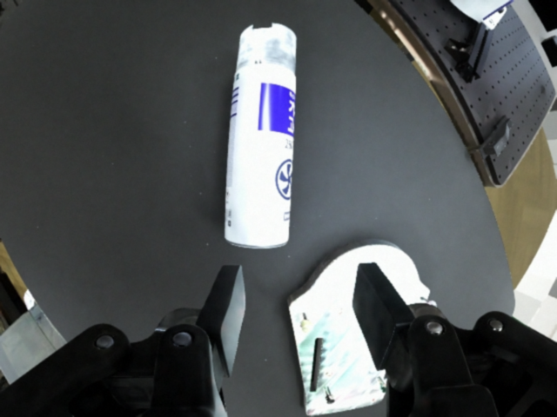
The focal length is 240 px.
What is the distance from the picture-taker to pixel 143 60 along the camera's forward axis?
228mm

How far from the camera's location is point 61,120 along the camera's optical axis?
224 millimetres

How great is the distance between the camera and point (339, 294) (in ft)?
0.824

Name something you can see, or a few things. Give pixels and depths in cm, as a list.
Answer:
- translucent lid [275,51]: 18.6 cm
- white can [255,105]: 18.9 cm

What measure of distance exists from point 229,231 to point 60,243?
263mm

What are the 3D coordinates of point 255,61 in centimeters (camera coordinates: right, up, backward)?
(-2.0, 12.7, -18.2)

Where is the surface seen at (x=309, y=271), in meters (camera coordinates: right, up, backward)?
(0.035, -0.072, -0.269)

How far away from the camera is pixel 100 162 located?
0.237m

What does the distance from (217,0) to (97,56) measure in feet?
0.583

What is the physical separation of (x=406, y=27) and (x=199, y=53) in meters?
0.286

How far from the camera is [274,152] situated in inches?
7.72

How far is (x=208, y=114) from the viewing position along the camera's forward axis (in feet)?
0.799

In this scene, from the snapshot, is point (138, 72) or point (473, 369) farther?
point (138, 72)

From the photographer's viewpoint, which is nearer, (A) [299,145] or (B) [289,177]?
(B) [289,177]

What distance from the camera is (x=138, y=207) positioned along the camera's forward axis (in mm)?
246

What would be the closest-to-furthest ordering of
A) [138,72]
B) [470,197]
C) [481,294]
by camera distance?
[138,72], [470,197], [481,294]

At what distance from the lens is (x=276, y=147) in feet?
0.644

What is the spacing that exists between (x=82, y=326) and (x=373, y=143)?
1.575 feet
